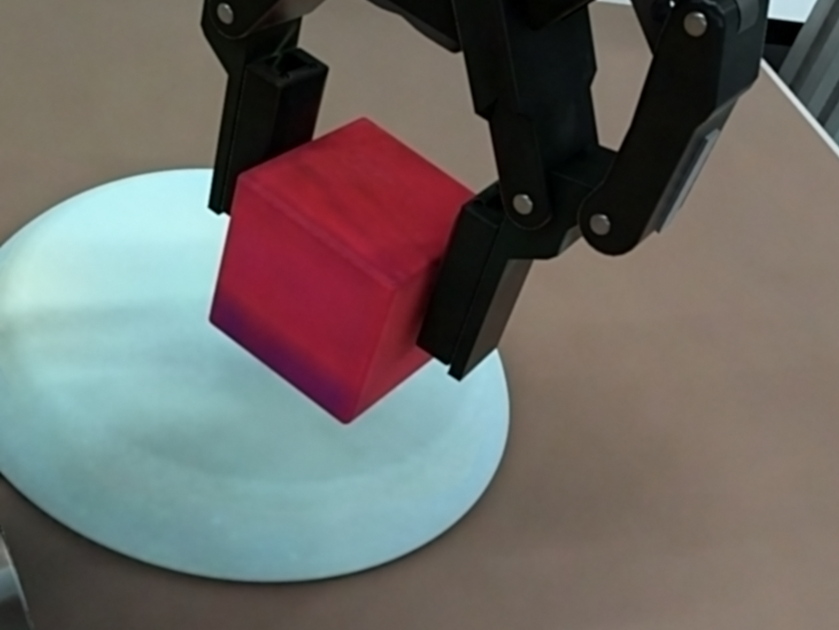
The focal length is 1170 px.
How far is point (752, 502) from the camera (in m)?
0.437
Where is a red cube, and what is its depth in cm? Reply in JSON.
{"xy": [314, 215], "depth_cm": 27.8}
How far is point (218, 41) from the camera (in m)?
0.282
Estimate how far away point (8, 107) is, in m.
0.451
